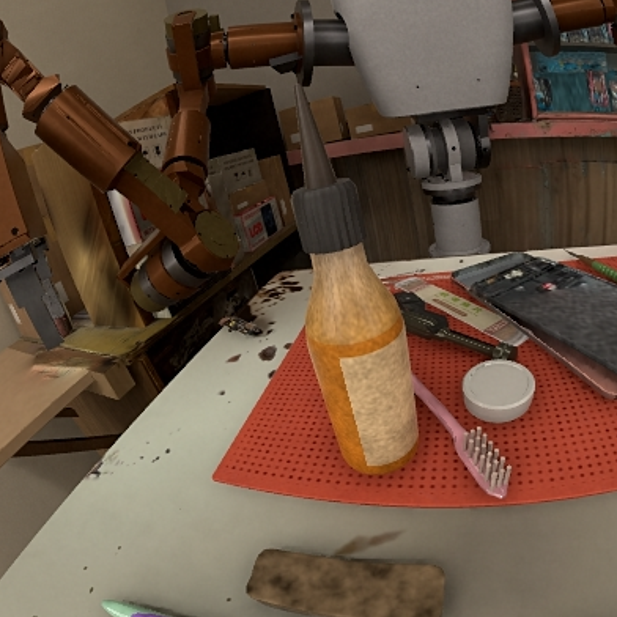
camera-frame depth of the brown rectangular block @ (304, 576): 9.1 cm
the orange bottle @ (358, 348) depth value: 10.0 cm
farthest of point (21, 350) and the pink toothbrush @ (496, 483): Point (21, 350)
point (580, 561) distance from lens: 7.0 cm
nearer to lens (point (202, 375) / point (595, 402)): Point (595, 402)
